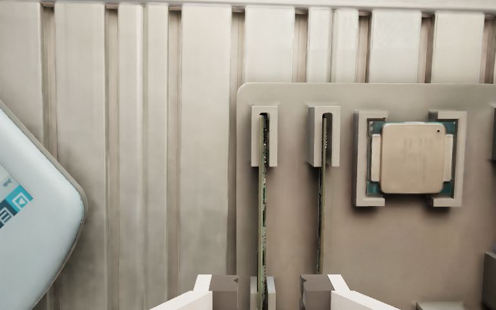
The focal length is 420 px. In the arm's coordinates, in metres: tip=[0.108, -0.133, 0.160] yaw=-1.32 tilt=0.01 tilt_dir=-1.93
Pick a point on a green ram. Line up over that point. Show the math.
Green ram: pixel (260, 275)
Going straight down, the gripper lands at: (260, 229)
Offset right in the picture ≈ 0.000 m
Offset up in the picture ≈ -0.028 m
Picture right, in the arm's axes = (cos(yaw), sin(yaw)) = (cos(-1.32), sin(-1.32)) = (0.248, -0.969)
Picture up, in the arm's axes = (-sin(yaw), cos(yaw)) = (0.969, 0.248)
Move = offset right × picture right + offset up × picture up = 0.000 × (0.248, -0.969) + (-0.028) × (0.969, 0.248) = (-0.027, -0.007) m
Goal = tip + move = (0.108, -0.133) + (-0.027, -0.007) = (0.081, -0.140) m
Length of the move = √((-0.027)² + (-0.007)²) = 0.028 m
Lined up to begin with (within 0.02 m)? 0.028 ≥ 0.02, so no
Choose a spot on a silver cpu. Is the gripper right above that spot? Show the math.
Silver cpu: pixel (421, 162)
Going straight down, the gripper lands at: (260, 229)
Offset right in the picture ≈ 0.097 m
Offset up in the picture ≈ 0.036 m
Picture right, in the arm's axes = (cos(yaw), sin(yaw)) = (cos(-1.32), sin(-1.32)) = (0.248, -0.969)
Picture up, in the arm's axes = (-sin(yaw), cos(yaw)) = (0.969, 0.248)
Move = offset right × picture right + offset up × picture up = 0.097 × (0.248, -0.969) + 0.036 × (0.969, 0.248) = (0.059, -0.085) m
Goal = tip + move = (0.108, -0.133) + (0.059, -0.085) = (0.167, -0.218) m
Length of the move = √(0.059² + (-0.085)²) = 0.103 m
Lined up (within 0.02 m)? 0.103 ≥ 0.02, so no
